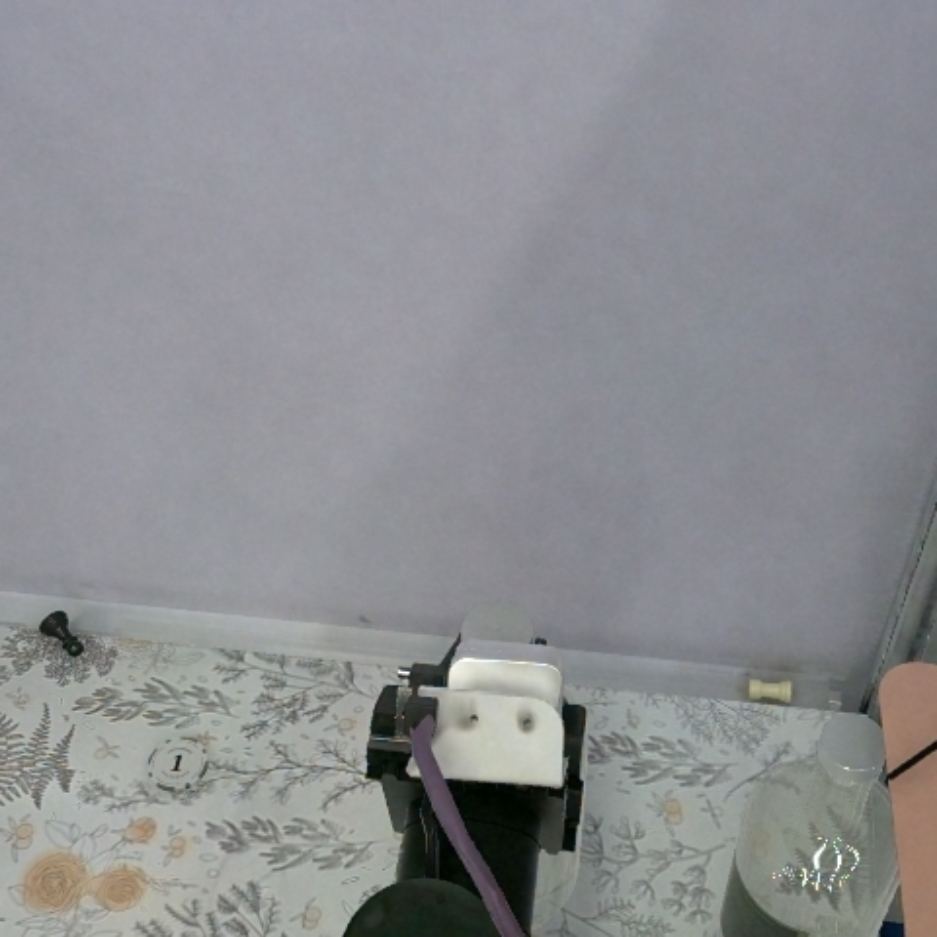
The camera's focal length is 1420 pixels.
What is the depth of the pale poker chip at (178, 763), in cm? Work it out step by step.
Physical size ~ 4.0 cm
Edges: (156, 786), (200, 741)
Size in pixels = sqrt((200 - 156)**2 + (786 - 741)**2) = 63 px
Distance from the camera = focal length * physical size / size in pixels = 1420 * 4.0 / 63 = 90.2 cm
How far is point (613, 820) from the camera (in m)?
0.91
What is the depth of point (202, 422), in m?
0.87
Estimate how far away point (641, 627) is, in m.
0.98
